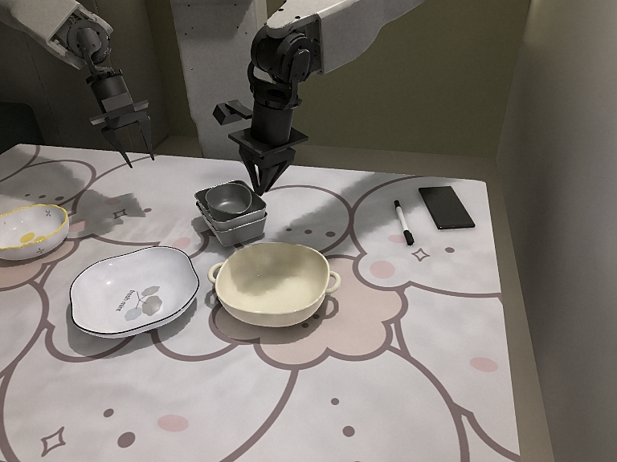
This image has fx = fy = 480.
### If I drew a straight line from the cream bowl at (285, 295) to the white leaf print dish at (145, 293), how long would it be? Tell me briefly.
About 0.227 m.

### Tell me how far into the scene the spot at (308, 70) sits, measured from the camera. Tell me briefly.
Looks like 0.639 m.

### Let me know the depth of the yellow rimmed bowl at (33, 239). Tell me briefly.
Roughly 0.906 m.

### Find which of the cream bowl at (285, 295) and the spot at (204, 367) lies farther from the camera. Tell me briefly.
The cream bowl at (285, 295) is deeper.

